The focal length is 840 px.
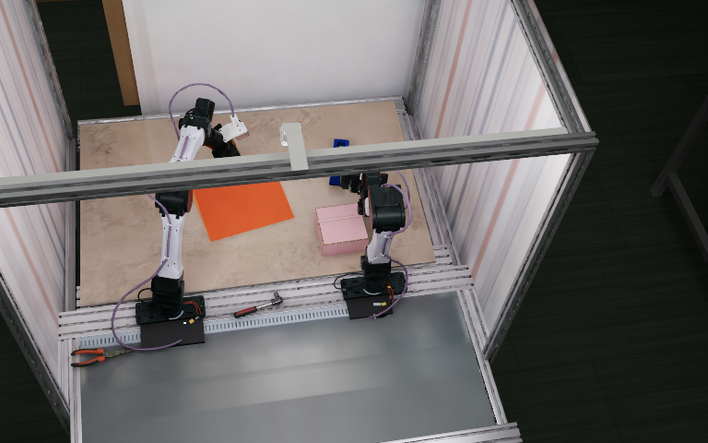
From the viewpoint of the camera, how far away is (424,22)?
273.5cm

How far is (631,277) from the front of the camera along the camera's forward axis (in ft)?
11.92

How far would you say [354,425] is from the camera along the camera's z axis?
7.612 feet

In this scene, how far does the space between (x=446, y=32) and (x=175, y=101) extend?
3.234 ft

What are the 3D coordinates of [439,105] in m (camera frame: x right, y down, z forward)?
(0.285, -0.387, 2.799)

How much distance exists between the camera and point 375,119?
2.98m

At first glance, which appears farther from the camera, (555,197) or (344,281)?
(344,281)

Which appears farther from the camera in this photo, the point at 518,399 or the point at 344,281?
the point at 518,399

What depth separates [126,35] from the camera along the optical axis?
2705 mm

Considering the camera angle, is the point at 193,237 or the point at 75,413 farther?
the point at 193,237

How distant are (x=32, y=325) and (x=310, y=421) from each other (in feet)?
2.54

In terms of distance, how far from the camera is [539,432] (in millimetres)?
3189

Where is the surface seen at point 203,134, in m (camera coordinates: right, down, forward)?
(-0.427, -0.247, 2.373)

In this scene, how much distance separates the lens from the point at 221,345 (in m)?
2.43

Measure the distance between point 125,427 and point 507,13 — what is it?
1485 mm

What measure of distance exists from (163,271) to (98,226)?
0.41 meters

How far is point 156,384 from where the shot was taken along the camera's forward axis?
2.34m
